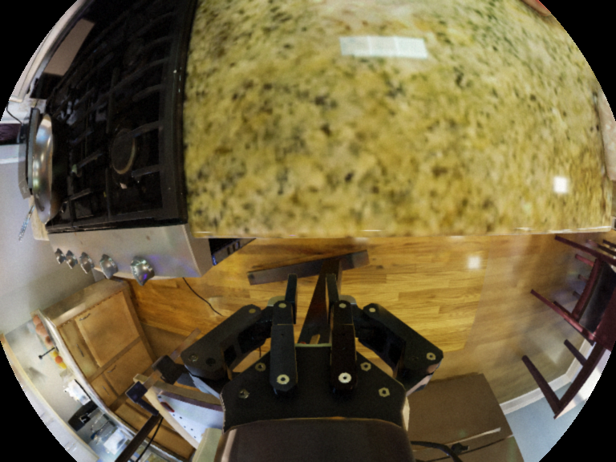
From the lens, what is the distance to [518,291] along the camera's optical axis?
1023 mm

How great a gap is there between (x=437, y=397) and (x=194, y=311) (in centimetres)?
189.4

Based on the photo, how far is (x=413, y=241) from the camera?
1.099 metres

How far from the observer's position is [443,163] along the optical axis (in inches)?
7.91

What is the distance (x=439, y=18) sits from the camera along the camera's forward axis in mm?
153

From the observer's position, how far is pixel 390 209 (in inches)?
8.75

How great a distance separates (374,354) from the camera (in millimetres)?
1295

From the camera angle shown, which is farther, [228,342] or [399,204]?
[399,204]

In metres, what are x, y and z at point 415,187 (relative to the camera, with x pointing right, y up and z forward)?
(0.111, 0.045, 0.212)

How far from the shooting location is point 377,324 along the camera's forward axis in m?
0.119

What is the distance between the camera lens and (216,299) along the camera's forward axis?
140.4cm

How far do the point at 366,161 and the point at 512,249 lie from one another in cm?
144.8

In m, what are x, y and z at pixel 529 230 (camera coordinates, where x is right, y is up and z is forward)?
(0.289, 0.001, 0.192)

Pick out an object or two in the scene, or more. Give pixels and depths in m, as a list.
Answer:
- dining chair (543,298): 0.854 m
- stove knob (138,269): 0.285 m
- stove grate (171,85): 0.215 m
- steel pan (58,181): 0.251 m

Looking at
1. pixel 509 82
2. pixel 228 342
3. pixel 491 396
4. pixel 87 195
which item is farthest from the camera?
pixel 491 396

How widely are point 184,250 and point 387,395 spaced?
11.25 inches

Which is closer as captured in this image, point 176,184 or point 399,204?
point 399,204

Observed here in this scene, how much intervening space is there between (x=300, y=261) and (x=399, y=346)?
1134mm
